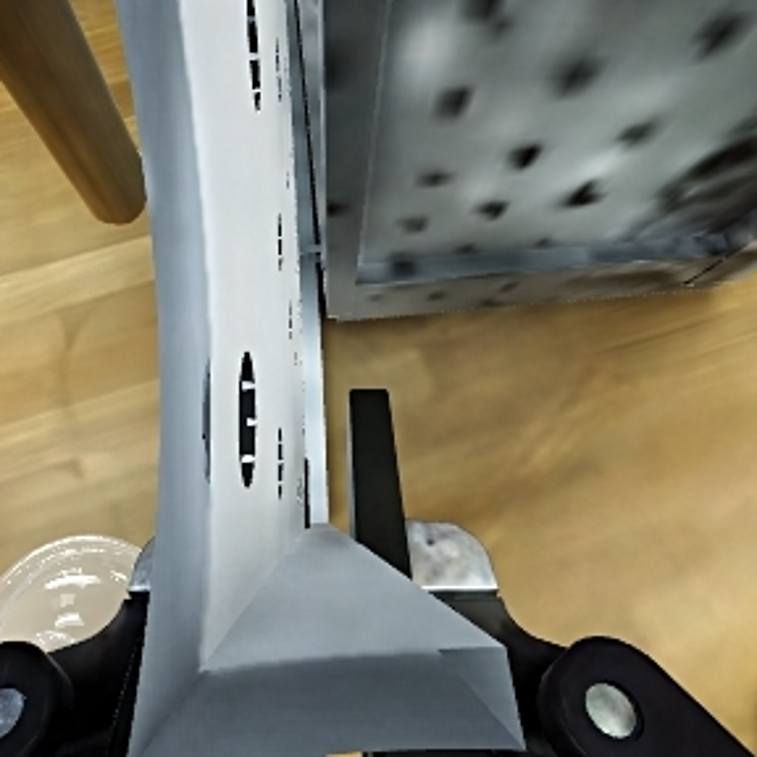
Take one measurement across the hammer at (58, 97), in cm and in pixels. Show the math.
Physical size: about 2.6 cm
Opposite edges: (26, 120), (99, 70)
Apparent size = sqrt((99 - 26)^2 + (120 - 70)^2) = 88 px
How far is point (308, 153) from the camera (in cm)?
28.9
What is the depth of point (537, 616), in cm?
22.5
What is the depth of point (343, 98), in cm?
11.6
